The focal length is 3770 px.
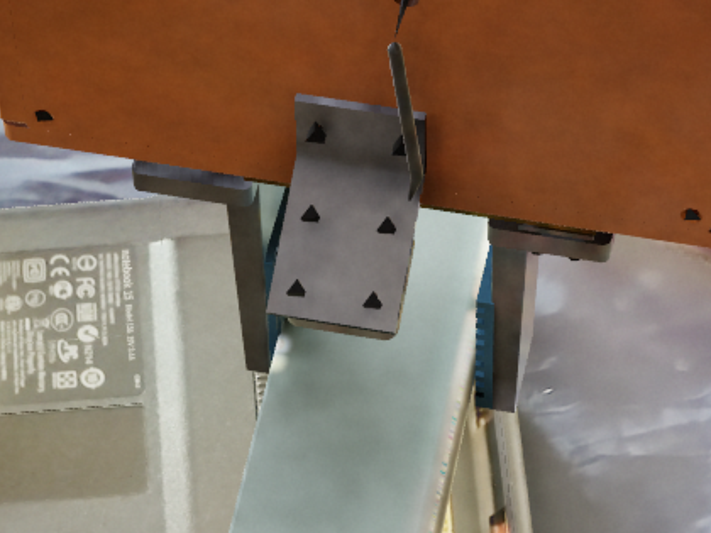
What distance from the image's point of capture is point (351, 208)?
776mm

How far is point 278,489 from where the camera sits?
32.67 inches

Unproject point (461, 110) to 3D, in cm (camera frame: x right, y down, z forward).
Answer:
(2.1, -3.1, 76.1)

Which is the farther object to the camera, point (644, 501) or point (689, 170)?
point (644, 501)

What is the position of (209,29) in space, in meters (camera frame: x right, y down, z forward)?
(-0.029, -0.048, 0.758)

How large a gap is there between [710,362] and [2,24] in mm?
349

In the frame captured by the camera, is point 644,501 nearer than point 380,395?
No

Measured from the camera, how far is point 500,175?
775 mm

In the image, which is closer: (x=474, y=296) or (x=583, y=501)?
(x=474, y=296)

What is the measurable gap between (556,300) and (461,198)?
29.7 centimetres

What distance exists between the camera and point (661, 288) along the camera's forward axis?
1.081 metres

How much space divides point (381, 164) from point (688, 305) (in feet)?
1.031

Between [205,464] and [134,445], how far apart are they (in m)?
0.021

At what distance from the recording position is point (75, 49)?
77.2 cm

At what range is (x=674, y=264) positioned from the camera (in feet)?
3.564

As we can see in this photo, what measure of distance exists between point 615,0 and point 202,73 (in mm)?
93

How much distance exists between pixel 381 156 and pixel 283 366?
0.091m

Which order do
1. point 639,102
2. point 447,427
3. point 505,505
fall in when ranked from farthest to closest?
1. point 505,505
2. point 447,427
3. point 639,102

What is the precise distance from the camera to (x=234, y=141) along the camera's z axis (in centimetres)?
78.5

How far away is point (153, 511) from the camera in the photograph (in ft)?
3.223

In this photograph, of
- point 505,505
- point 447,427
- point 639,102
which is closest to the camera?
point 639,102

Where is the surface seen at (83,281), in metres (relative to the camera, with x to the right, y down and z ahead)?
(-0.074, 0.004, 1.031)

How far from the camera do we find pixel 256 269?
83.6 cm
